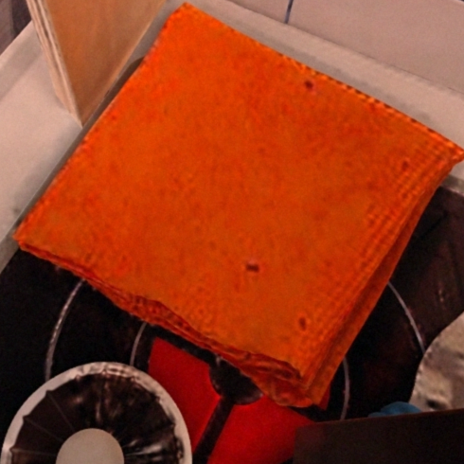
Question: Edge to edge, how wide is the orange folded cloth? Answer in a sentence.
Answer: The orange folded cloth has a width of 10.3 centimeters.

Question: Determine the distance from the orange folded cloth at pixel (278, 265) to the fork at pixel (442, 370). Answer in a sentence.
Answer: From the orange folded cloth at pixel (278, 265) to the fork at pixel (442, 370) it is 5.3 centimeters.

